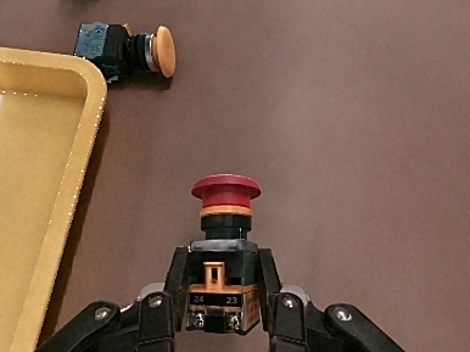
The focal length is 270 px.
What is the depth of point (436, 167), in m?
0.231
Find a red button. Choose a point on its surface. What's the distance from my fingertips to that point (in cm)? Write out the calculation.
Where the fingertips would meet: at (225, 265), depth ≈ 14.9 cm
Red button: at (224, 269), depth ≈ 12.4 cm
Forward = object depth − fingertip depth = 12.4 − 14.9 = -2.5 cm
Right of the fingertips ≈ 0.0 cm
Down from the fingertips ≈ -0.3 cm
Distance = √(forward² + right² + down²) = √((-2.5)² + 0.0² + (-0.3)²) = 2.5 cm
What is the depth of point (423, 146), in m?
0.236
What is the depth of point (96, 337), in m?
0.090
